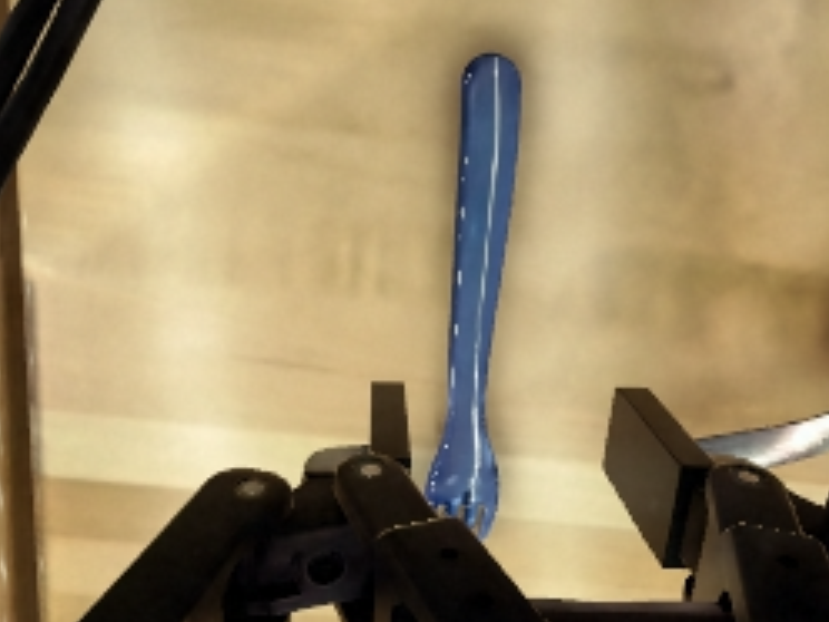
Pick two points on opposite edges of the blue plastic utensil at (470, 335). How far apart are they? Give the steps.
Actual size ≈ 14.8 cm
Edge pixels: (460, 504), (488, 53)
Size in the image = √((488 - 460)² + (504 - 53)²) = 452 px
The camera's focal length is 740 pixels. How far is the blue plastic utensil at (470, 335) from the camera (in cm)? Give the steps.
Distance from the camera = focal length × actual size / size in the image = 740 × 14.8 / 452 = 24.2 cm
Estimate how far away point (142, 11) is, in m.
0.218
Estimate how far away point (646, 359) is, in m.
0.259
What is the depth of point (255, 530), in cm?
10.7
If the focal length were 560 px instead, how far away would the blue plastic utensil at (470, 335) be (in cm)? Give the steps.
Distance from the camera = focal length × actual size / size in the image = 560 × 14.8 / 452 = 18.3 cm
